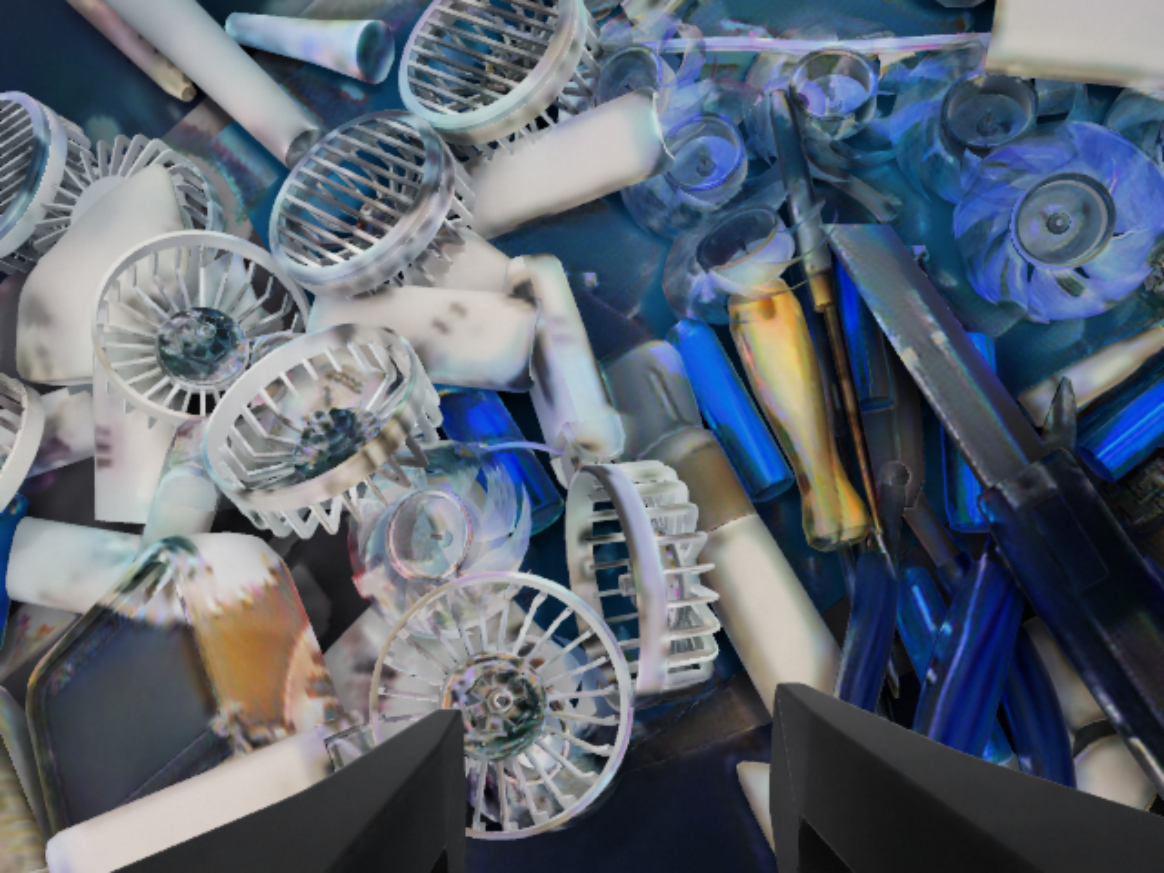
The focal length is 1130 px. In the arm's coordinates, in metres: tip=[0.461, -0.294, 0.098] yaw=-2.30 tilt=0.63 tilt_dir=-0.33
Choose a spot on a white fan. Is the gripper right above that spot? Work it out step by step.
White fan: pixel (506, 721)
Spot straight below the gripper: (795, 747)
Offset right in the image ≈ -0.069 m
Offset up in the image ≈ 0.007 m
Image right, in the arm's axes = (cos(yaw), sin(yaw)) = (cos(-2.30), sin(-2.30)) = (-0.666, -0.746)
Image up, in the arm's axes = (-sin(yaw), cos(yaw)) = (0.746, -0.666)
Move = offset right * image right + offset up * image up = -0.069 * (-0.666, -0.746) + 0.007 * (0.746, -0.666) = (0.051, 0.047) m
Target = tip + move = (0.461, -0.294) + (0.051, 0.047) = (0.512, -0.247) m
Length of the move = sqrt(0.051^2 + 0.047^2) = 0.069 m
Lined up (within 0.02 m)? 0.069 >= 0.02, so no
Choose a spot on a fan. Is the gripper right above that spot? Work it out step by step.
Fan: pixel (326, 441)
Spot straight below the gripper: (795, 747)
Offset right in the image ≈ -0.117 m
Offset up in the image ≈ 0.080 m
Image right, in the arm's axes = (cos(yaw), sin(yaw)) = (cos(-2.30), sin(-2.30)) = (-0.666, -0.746)
Image up, in the arm's axes = (-sin(yaw), cos(yaw)) = (0.746, -0.666)
Move = offset right * image right + offset up * image up = -0.117 * (-0.666, -0.746) + 0.080 * (0.746, -0.666) = (0.138, 0.034) m
Target = tip + move = (0.461, -0.294) + (0.138, 0.034) = (0.599, -0.260) m
Length of the move = sqrt(0.138^2 + 0.034^2) = 0.142 m
Lined up (within 0.02 m)? 0.142 >= 0.02, so no
